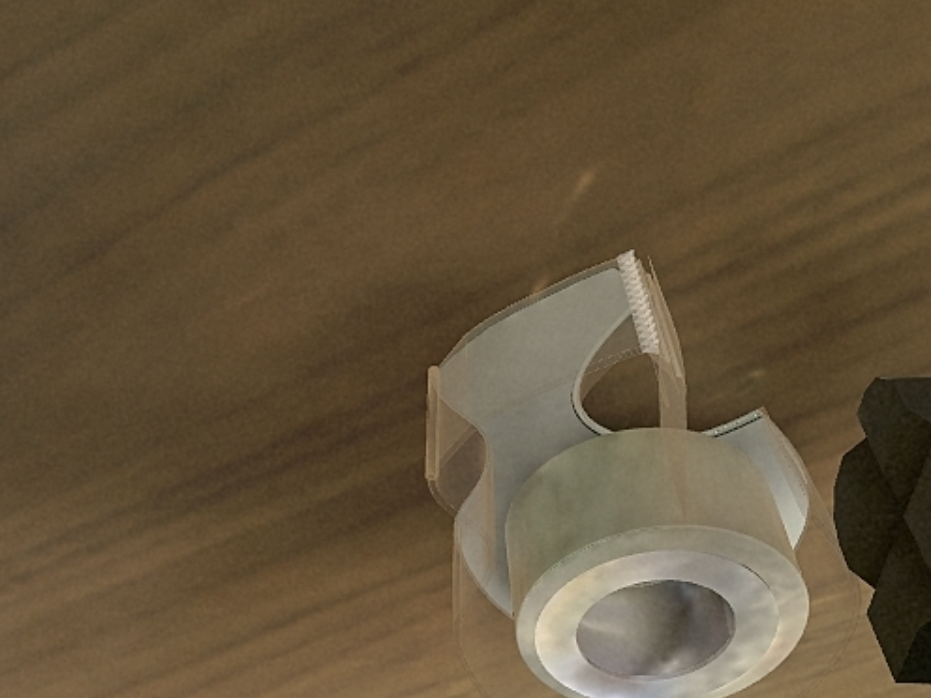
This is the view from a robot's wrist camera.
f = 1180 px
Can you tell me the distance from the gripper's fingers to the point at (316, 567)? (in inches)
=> around 4.2 inches
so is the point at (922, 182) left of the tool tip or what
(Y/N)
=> N
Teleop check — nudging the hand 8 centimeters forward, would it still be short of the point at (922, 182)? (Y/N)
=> N
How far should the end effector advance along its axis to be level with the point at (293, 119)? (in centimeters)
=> around 6.0 centimeters
